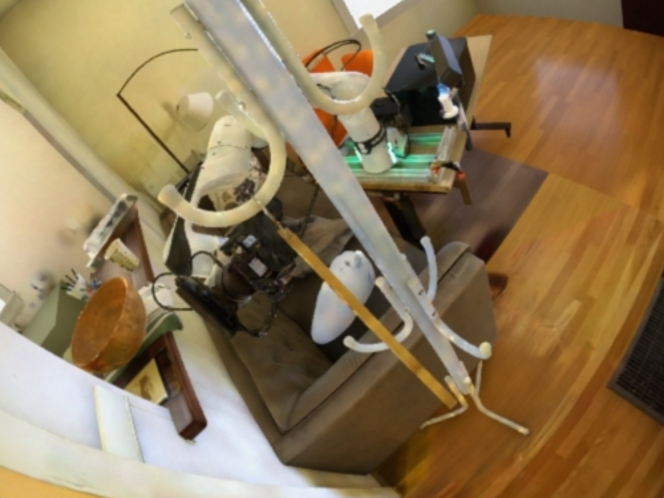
So how far is the tray at (97, 246) from the spot at pixel (280, 363)? Round it.
114 centimetres

Looking at this photo, what's the depth of the tray at (97, 246)? Round it.
148 centimetres

Checking: how far is the white coat stand at (259, 63) from my camera right now? Round it.
26 centimetres

Where along the depth axis is the spot at pixel (106, 411), counting from the camera? Round it.
46 centimetres

Estimate depth: the patterned paper cup at (125, 259). Round it.
107 centimetres

How far off is the brown wooden bowl at (109, 322) from whoever took this picture? Round it.
88 centimetres

How far is the spot at pixel (221, 134) from me, looking through this camera? Round it.
78 centimetres

What's the camera's distance to the spot at pixel (608, 288)? Round it.
125 centimetres

